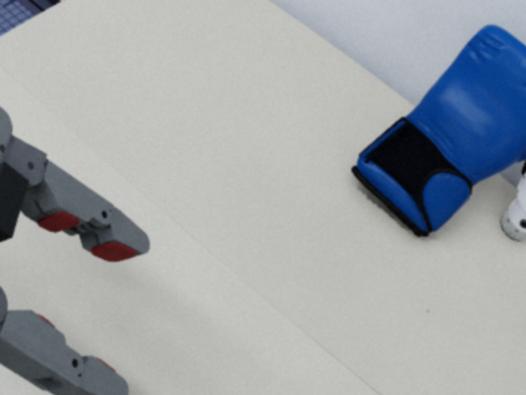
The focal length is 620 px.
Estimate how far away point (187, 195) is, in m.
0.72
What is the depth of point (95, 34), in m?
0.79
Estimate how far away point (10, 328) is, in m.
0.33
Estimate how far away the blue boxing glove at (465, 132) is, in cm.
76.1
